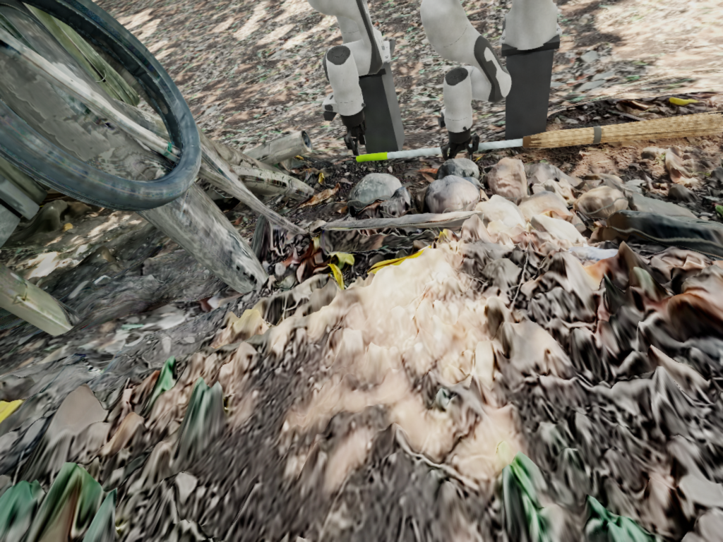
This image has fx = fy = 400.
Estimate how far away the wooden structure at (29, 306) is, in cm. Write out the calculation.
Physical size ≈ 8.1 cm
Edge pixels: (22, 318), (41, 289)
Apparent size = sqrt((41 - 22)^2 + (318 - 289)^2) = 35 px
Distance from the camera = focal length * physical size / apparent size = 400 * 8.1 / 35 = 92.6 cm
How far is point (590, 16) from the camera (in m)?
2.37
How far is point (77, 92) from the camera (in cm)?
77.7
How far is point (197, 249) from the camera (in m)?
1.02
